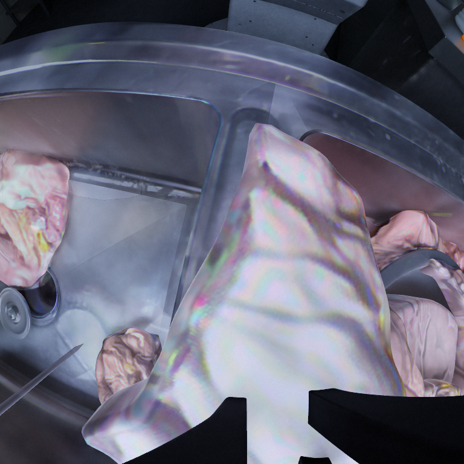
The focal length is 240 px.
Which way is the drain stopper from the gripper, left or right?
left
What's the distance from my viewpoint to the drain stopper?
approx. 24.1 centimeters
